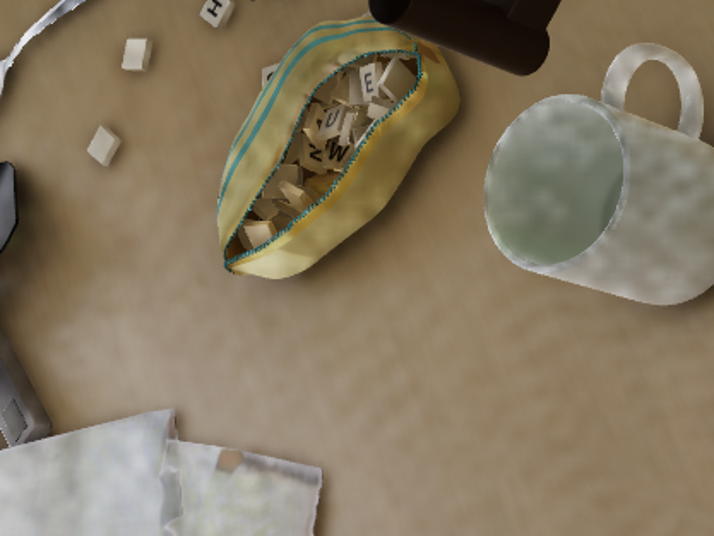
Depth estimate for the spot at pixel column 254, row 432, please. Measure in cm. Roughly 120.6 cm.
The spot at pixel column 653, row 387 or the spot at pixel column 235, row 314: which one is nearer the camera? Closer: the spot at pixel column 653, row 387
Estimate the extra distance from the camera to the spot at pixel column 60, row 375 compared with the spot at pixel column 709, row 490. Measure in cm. Around 32.5 cm deeper.
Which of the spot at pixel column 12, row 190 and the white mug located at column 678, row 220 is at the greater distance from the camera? The spot at pixel column 12, row 190 is the more distant one.
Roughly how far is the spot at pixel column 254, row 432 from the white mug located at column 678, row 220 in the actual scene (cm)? About 33.0 cm apart.
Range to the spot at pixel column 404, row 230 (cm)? Its depth is about 115.6 cm.
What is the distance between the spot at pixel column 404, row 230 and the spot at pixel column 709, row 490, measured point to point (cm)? The distance is about 24.0 cm.
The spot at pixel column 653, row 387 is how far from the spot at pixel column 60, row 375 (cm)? Just about 43.7 cm.
